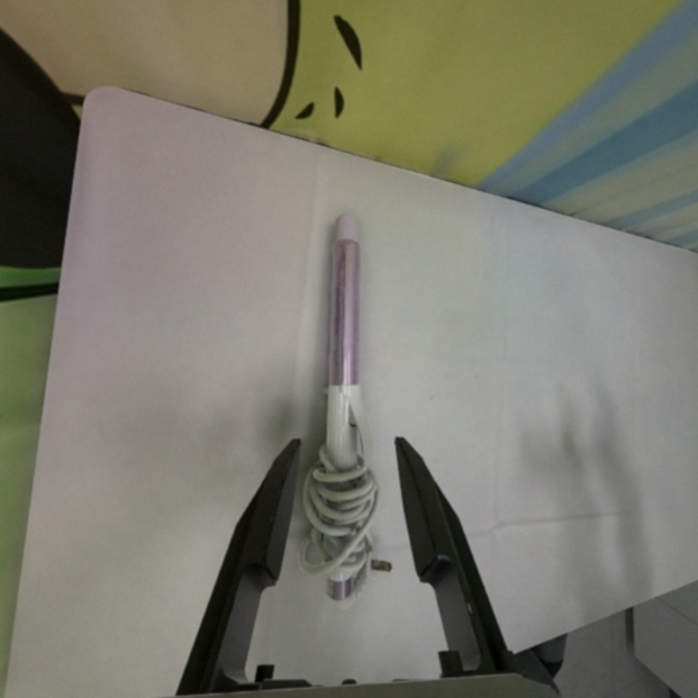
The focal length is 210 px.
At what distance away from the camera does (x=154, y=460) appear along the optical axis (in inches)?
7.33

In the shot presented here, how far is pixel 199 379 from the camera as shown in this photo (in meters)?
0.196

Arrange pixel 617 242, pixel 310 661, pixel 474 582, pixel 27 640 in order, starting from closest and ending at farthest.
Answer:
pixel 474 582, pixel 27 640, pixel 310 661, pixel 617 242

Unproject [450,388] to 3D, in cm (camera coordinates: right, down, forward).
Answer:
(12.6, 4.8, 26.1)

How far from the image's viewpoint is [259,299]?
0.209 metres

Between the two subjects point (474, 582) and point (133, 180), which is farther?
point (133, 180)

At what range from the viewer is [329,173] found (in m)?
0.230

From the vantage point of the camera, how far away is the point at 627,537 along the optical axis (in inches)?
13.16

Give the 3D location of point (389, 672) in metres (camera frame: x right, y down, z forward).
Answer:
(0.044, 0.349, 0.234)

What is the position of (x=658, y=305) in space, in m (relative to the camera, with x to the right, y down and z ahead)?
(0.559, -0.081, 0.373)

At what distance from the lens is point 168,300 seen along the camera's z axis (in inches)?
7.51

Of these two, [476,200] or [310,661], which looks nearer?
[310,661]

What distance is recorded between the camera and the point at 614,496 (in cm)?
32.9

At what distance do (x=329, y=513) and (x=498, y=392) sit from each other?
0.830 ft

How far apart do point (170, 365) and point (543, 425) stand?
1.507 ft

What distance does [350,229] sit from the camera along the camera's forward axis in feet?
0.676

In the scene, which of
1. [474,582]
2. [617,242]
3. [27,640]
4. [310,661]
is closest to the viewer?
[474,582]

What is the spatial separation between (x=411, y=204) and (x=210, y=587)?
0.447m

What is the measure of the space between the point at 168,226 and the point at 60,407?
174mm

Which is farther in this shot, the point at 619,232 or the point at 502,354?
the point at 619,232

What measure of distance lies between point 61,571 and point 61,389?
14.2 centimetres

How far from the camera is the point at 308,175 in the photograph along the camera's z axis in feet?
0.736

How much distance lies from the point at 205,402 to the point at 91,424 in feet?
0.271
